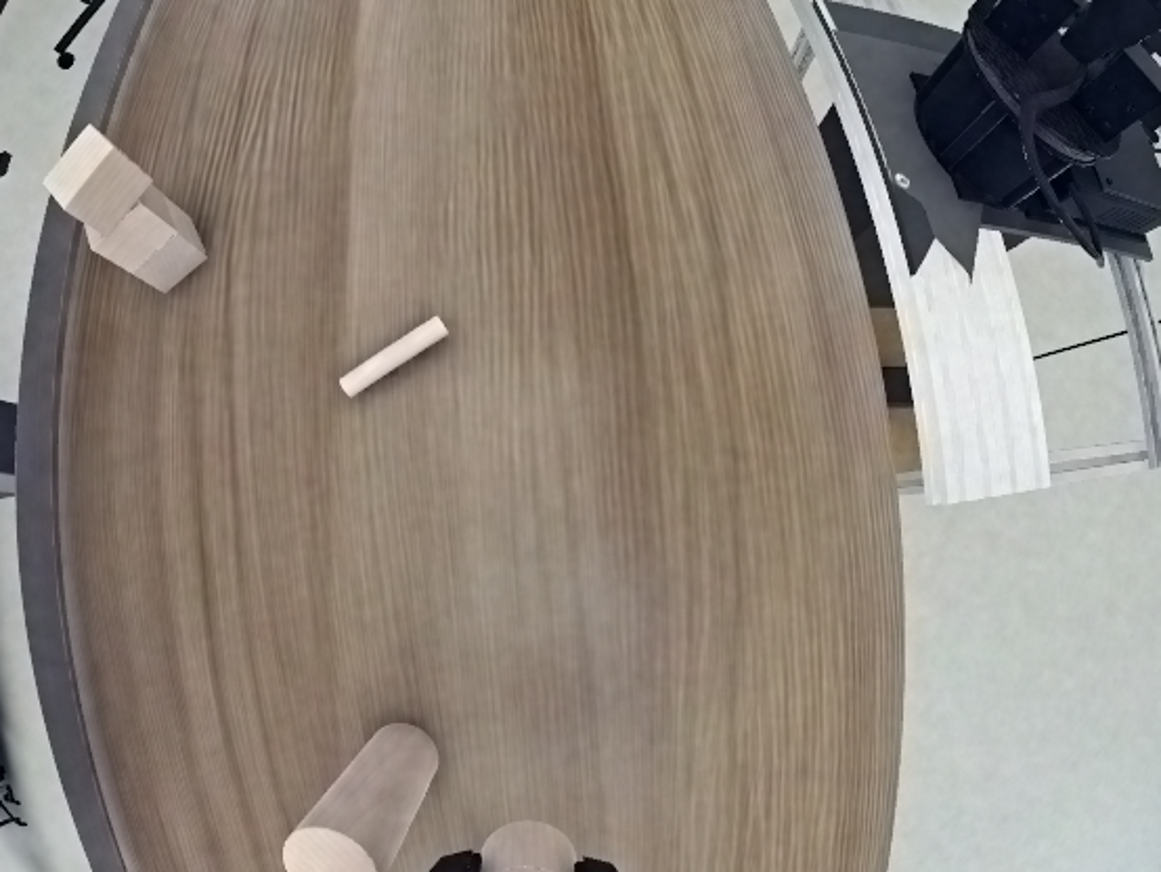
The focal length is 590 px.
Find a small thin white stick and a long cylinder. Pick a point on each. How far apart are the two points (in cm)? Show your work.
Small thin white stick: pixel (428, 330), depth ≈ 22.3 cm
Long cylinder: pixel (338, 843), depth ≈ 13.1 cm
Gap across the image ≈ 15.8 cm
Depth gap = 22.3 − 13.1 = 9.2 cm
Total distance = √(gap across the image² + depth gap²) = √(15.8² + 9.2²) = 18.3 cm
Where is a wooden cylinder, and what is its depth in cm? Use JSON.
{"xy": [545, 862], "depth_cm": 13.0}
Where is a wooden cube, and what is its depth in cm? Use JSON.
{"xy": [172, 260], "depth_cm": 22.1}
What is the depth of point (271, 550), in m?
0.228
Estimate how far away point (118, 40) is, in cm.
24.3
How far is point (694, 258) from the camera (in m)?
0.232
